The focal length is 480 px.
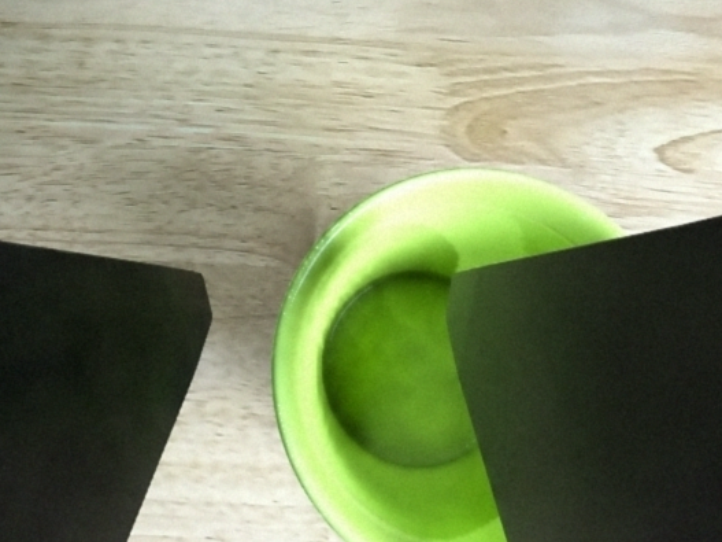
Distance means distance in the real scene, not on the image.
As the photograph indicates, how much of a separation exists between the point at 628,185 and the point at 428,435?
0.138m

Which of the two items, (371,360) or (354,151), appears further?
(354,151)

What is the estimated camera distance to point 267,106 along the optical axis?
209mm

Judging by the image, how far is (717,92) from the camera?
0.221 metres

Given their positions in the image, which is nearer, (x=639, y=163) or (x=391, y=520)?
(x=391, y=520)

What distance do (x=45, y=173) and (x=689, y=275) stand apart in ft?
0.763

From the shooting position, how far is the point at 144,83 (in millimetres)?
209

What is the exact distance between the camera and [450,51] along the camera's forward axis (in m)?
0.219

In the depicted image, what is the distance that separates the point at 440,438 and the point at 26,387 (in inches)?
6.18

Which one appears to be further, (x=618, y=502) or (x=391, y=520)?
(x=391, y=520)

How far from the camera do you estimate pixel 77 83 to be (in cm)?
20.7

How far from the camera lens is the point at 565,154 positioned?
0.211 metres

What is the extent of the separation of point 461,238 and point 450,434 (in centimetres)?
8.1

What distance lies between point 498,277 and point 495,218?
61 mm

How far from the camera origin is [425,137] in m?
0.210

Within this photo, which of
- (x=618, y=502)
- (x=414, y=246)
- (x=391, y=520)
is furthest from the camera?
(x=414, y=246)

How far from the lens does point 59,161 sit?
20.0 centimetres

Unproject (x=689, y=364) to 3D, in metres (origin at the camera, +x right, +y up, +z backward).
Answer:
(0.020, -0.006, -0.029)

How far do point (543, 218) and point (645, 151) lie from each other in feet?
0.458

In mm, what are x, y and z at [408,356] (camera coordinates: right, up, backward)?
(18, -32, -182)

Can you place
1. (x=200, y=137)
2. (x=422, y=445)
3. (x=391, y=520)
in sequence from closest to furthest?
(x=391, y=520) < (x=422, y=445) < (x=200, y=137)

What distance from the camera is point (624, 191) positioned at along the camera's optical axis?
0.209 meters

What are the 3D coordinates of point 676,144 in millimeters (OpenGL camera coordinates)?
(141, 57, -215)
